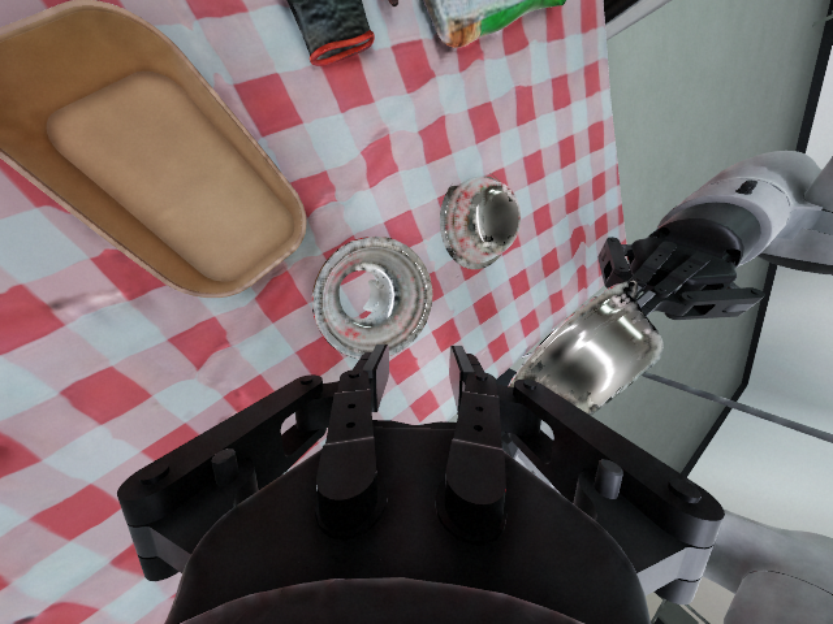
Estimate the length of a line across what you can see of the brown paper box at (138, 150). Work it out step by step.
True size ≈ 12.1 cm
Opposite edges: (82, 222), (200, 72)
Apparent size = √((200 - 82)² + (222 - 72)²) = 191 px
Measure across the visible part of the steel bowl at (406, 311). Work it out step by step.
True size ≈ 13.1 cm
Opposite edges: (312, 297), (431, 297)
Apparent size = 431 - 312 = 119 px
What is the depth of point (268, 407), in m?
0.085
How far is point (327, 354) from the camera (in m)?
0.296
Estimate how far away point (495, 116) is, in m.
0.330
